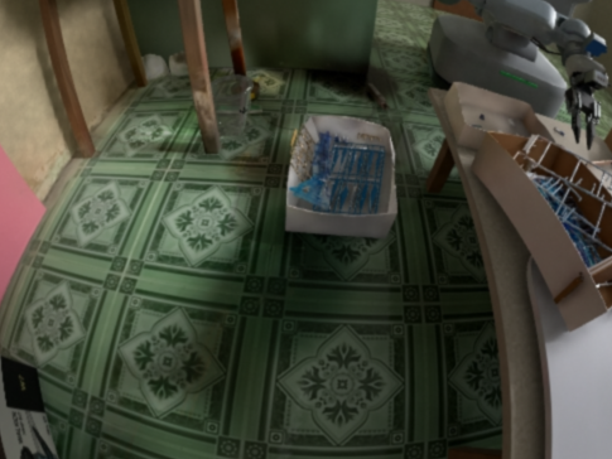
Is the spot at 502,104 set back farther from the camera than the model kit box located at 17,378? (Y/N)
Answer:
Y.
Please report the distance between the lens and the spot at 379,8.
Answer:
The spot at 379,8 appears at a camera distance of 174 cm.
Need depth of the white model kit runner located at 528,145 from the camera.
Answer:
In camera coordinates, the white model kit runner located at 528,145 has a depth of 39 cm.
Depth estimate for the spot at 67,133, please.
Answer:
The spot at 67,133 is at a depth of 74 cm.
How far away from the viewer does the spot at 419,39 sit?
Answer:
Looking through the camera, the spot at 419,39 is about 138 cm away.
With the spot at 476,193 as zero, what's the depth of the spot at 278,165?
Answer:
Compared with the spot at 476,193, the spot at 278,165 is farther from the lens by 35 cm.
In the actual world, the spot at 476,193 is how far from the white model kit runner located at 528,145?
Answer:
The straight-line distance between the spot at 476,193 and the white model kit runner located at 528,145 is 14 cm.
